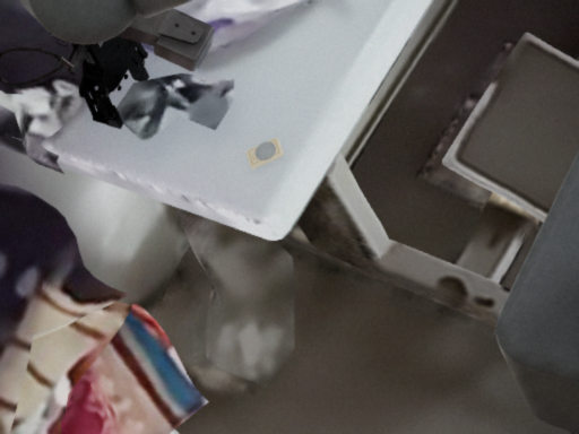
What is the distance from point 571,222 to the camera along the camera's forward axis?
6.503 ft

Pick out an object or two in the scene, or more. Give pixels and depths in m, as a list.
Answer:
- beige rectangular slip (252, 154): 1.594 m

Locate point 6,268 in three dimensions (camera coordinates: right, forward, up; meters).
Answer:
(-0.327, 1.736, -0.059)

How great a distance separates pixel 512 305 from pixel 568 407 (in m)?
0.153

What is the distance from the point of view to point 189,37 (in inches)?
57.78

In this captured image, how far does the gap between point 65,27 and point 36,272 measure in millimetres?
699

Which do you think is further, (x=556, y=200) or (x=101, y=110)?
(x=556, y=200)

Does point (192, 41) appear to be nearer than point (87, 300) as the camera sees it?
Yes

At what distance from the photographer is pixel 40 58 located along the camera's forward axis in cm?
174.6

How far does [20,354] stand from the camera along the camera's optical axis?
1.712m

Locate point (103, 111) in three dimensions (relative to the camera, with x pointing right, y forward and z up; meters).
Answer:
(-0.198, 1.598, 0.112)

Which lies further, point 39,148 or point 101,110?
point 39,148

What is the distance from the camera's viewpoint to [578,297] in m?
1.916

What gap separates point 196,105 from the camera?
5.324ft

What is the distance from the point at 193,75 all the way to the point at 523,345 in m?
0.576

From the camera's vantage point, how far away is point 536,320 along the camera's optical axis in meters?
1.919

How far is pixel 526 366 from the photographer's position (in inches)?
75.12

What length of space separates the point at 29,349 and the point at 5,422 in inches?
3.47
